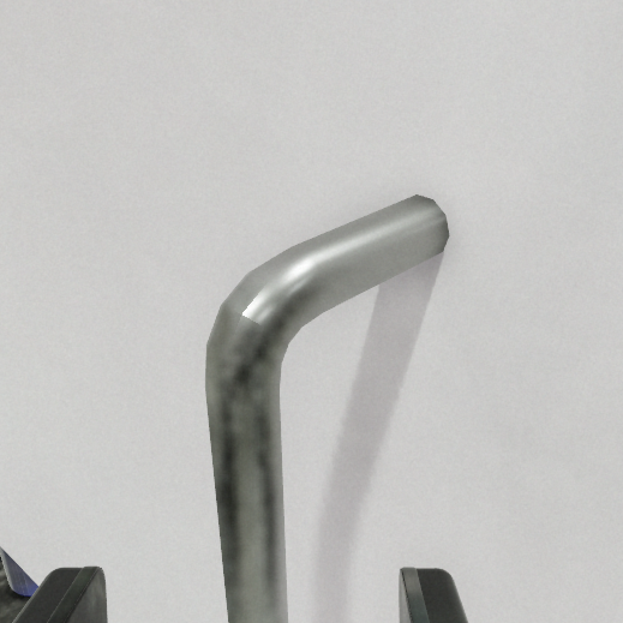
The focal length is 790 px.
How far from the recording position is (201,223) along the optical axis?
130mm

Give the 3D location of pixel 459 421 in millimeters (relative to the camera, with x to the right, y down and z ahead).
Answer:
(20, 15, 104)

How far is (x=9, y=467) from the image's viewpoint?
25.7 centimetres

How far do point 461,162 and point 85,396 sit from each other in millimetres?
129

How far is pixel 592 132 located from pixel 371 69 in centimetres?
2.8

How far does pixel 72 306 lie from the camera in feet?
0.579

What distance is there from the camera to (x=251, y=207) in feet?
0.390

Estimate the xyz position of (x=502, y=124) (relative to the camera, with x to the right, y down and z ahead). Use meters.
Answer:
(0.020, -0.020, 0.084)

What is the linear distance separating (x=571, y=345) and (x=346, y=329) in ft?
0.117

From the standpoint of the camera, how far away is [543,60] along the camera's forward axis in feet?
0.257

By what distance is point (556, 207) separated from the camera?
0.271 feet

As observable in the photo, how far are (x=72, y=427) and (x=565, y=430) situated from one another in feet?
0.479

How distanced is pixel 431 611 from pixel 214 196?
71mm

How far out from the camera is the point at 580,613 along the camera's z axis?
10.0cm

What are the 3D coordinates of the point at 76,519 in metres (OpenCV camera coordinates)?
(-0.069, 0.061, 0.229)

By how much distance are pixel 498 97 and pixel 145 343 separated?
96 mm

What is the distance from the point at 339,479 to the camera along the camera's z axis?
128mm

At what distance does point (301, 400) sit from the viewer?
12.7 centimetres
